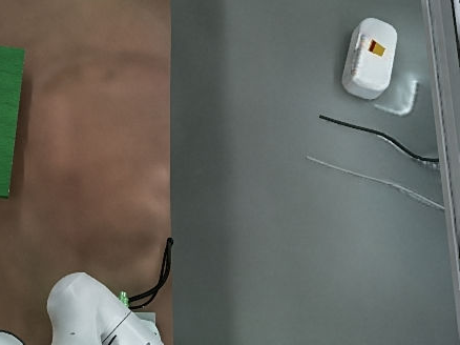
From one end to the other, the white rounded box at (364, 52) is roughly 0.29 metres.
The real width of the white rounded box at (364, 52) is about 0.16 metres.
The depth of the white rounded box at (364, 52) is 2.85 metres.
